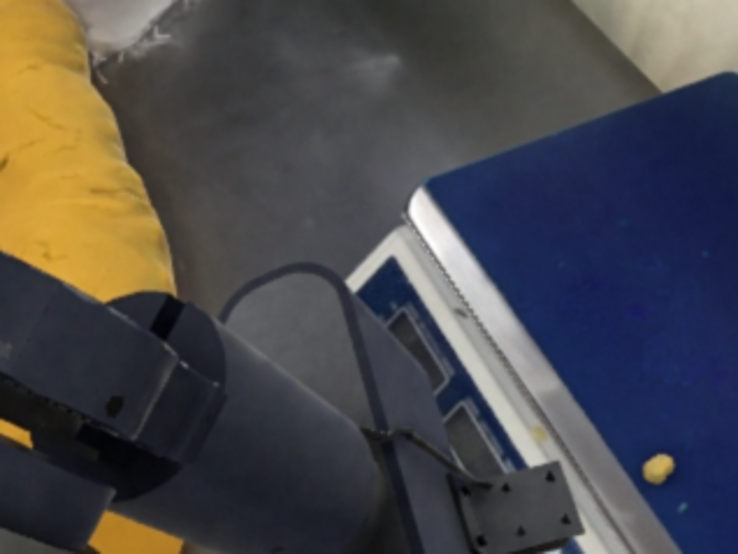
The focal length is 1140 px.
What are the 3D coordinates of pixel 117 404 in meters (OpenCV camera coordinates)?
(-0.043, 0.022, 0.201)

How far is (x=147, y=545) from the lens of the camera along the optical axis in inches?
23.90

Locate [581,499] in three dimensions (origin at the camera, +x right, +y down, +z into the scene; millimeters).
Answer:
(101, 106, 538)

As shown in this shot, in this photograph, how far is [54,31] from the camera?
33.25 inches

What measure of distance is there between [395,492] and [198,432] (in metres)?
0.10

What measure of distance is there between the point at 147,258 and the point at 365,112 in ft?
0.74

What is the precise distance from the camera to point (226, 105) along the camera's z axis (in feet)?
2.83

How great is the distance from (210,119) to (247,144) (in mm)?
41

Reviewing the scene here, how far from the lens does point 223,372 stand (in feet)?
0.79

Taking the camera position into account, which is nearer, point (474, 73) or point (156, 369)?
point (156, 369)

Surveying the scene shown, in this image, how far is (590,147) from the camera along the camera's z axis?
0.65m

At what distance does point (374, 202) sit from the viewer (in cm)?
79.0

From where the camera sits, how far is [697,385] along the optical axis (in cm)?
54.1

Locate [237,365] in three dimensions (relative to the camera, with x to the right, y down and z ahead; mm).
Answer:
(-27, 19, 246)

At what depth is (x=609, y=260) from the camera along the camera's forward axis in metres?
0.59

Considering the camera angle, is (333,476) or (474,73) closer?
(333,476)

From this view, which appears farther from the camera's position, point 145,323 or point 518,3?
point 518,3

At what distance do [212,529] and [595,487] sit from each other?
0.30 m

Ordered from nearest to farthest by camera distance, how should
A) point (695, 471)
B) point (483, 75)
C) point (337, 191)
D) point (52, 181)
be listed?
point (695, 471), point (52, 181), point (337, 191), point (483, 75)

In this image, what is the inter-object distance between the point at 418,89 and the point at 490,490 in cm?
51.9

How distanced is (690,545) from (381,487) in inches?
8.62

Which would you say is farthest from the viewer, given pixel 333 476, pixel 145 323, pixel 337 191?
pixel 337 191

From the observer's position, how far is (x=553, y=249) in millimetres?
603
